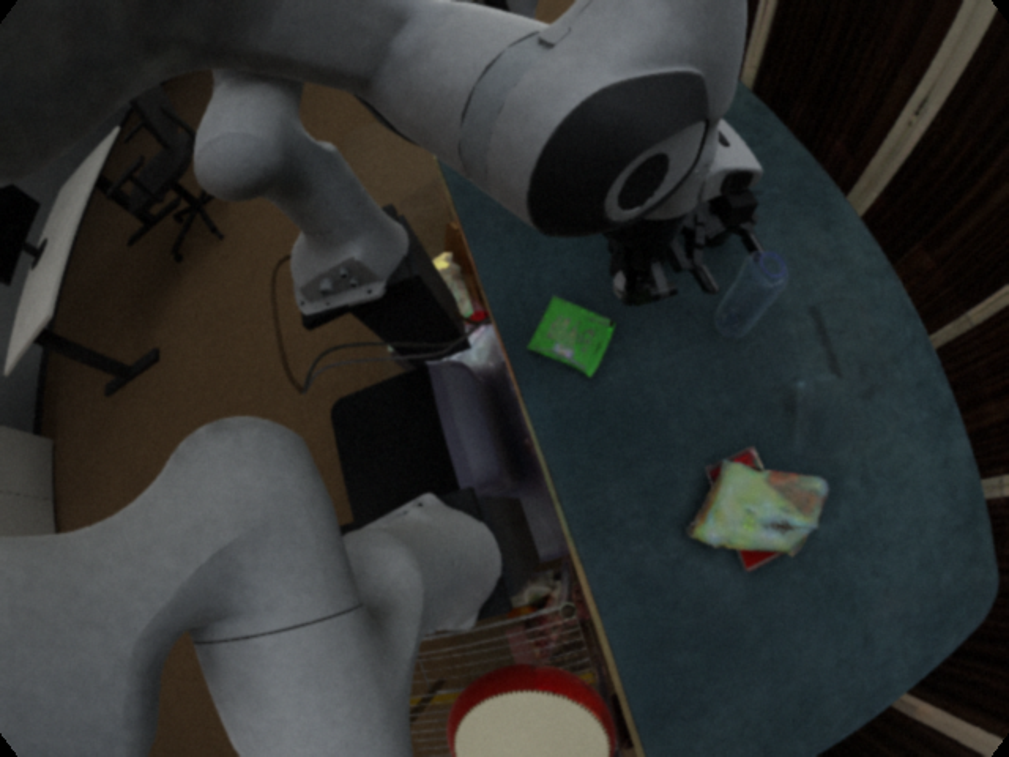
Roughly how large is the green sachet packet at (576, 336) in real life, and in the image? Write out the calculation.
Real size ≈ 10.0 cm
Endpoints: (541, 320), (605, 350)
Size in the image = √((605 − 541)² + (350 − 320)²) = 71 px
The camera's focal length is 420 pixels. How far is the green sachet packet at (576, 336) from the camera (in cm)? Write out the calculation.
Depth = focal length × real size / size in the image = 420 × 10.0 / 71 = 59.2 cm
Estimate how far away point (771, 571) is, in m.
0.442
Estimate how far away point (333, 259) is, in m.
0.571
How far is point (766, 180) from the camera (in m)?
0.601
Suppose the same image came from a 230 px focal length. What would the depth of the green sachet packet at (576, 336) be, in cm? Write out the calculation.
Depth = focal length × real size / size in the image = 230 × 10.0 / 71 = 32.4 cm
